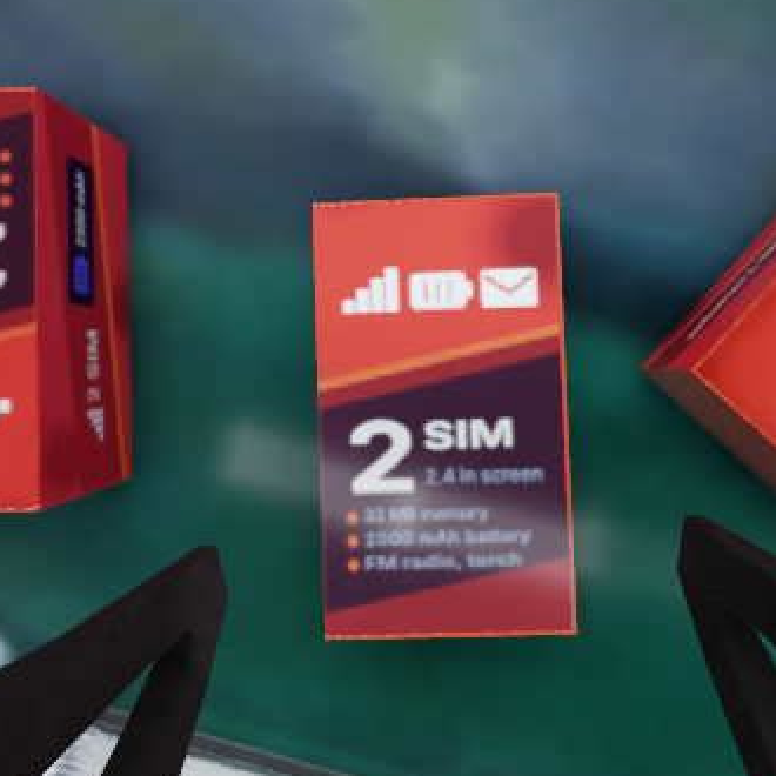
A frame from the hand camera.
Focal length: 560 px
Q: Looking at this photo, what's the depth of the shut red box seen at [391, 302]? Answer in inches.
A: Roughly 7.2 in from the viewpoint.
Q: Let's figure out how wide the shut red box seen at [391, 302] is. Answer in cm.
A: Close to 7.9 cm.
